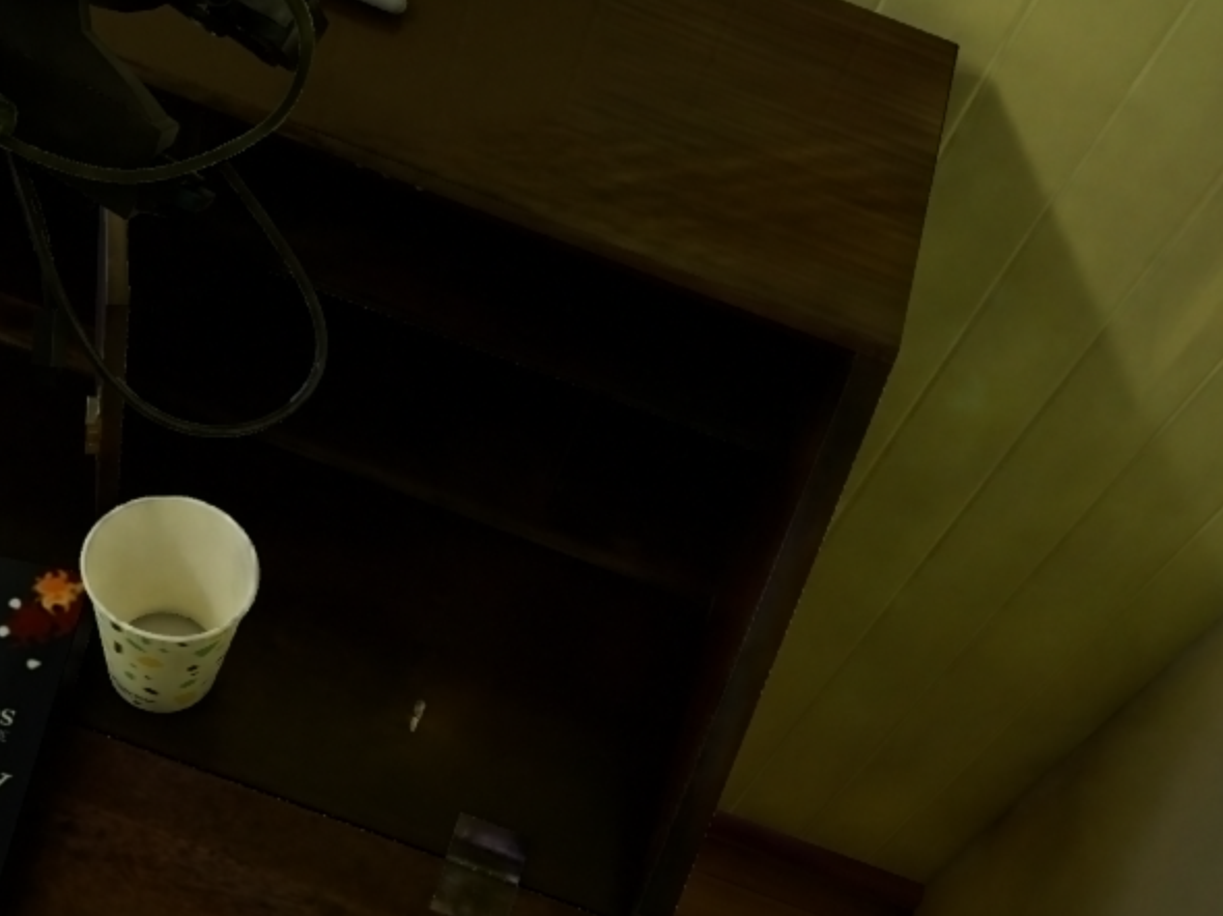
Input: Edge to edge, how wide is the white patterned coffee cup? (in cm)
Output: 8.5
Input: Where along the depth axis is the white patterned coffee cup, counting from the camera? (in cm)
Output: 94.4
